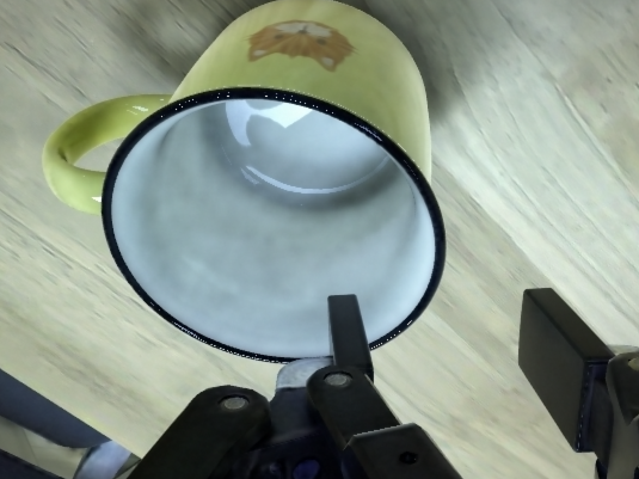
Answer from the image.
Guess how far the mug near (324,116) is from the lens. Use a full sentence.
From where the picture was taken, the mug near (324,116) is about 9.8 inches away.
Where along the depth axis is the spot at (450,458), counting from the camera? Use a full sentence.
The camera sees the spot at (450,458) at a depth of 15.1 inches.
Which is the far one, the spot at (239,206) or the spot at (88,190)? Use a full sentence.
Of the spot at (239,206) and the spot at (88,190), the one with the larger depth is the spot at (239,206).
Compared with the spot at (462,412), is the spot at (260,197) farther from the camera? Yes or no?
No.
How far apart, point to point, are the mug near (324,116) and the spot at (474,212)? Use a full sentence.
The distance of the mug near (324,116) from the spot at (474,212) is about 3.0 inches.
Where along the depth axis is the spot at (171,174), counting from the camera? Use a full sentence.
Measured from the camera, the spot at (171,174) is 8.9 inches away.
i need the depth for the spot at (474,212)
Tell me briefly.
The spot at (474,212) is at a depth of 11.0 inches.
